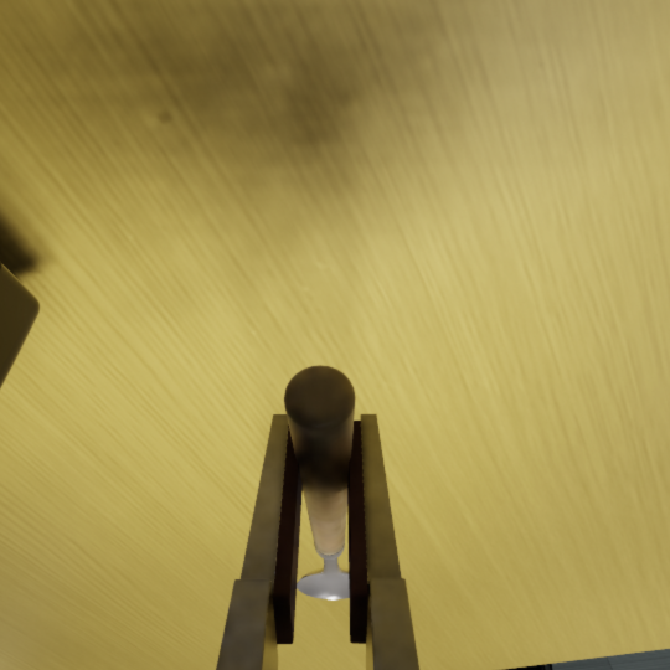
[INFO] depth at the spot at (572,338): 25 cm
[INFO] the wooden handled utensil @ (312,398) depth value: 12 cm
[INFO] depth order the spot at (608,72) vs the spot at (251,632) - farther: the spot at (608,72)
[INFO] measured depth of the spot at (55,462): 32 cm
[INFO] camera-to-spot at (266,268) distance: 23 cm
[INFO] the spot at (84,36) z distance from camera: 18 cm
